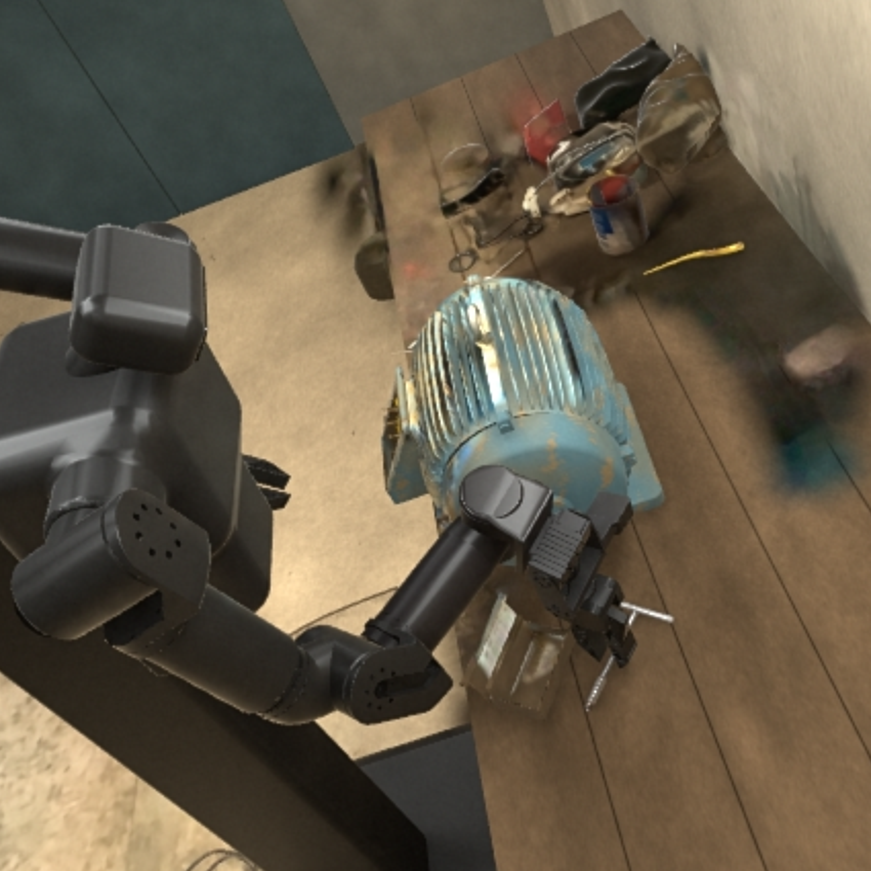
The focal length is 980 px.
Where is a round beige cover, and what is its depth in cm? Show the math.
Location: (464, 164)
Endpoints: (443, 170), (489, 154)
Apparent span = √((489 − 443)² + (170 − 154)²) = 49 px
True span ≈ 11.6 cm
Depth = focal length × true span / apparent span = 980 × 11.6 / 49 = 232.0 cm
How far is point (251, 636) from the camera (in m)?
0.93
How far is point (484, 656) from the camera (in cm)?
134.2
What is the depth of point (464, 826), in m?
1.90
